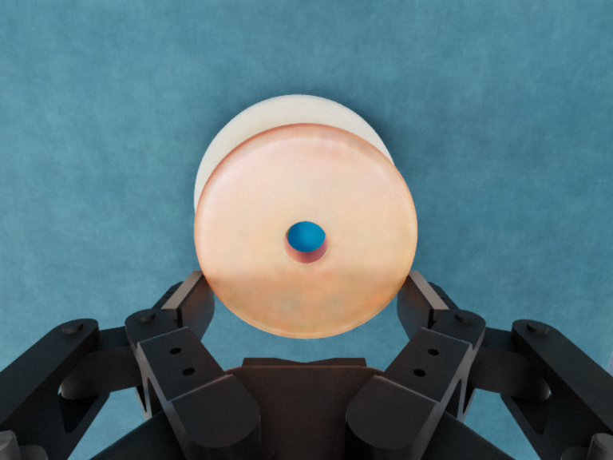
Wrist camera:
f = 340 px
* **depth to the orange ring toy seen at [262, 203]:** 12.6 cm.
* **direct distance point [104, 116]–the orange ring toy seen at [262, 203]:** 13.0 cm.
* **point [323, 367] compared to point [323, 148], nearer:** Point [323, 367].
* **closest between point [104, 116] and point [317, 314]:** Point [317, 314].
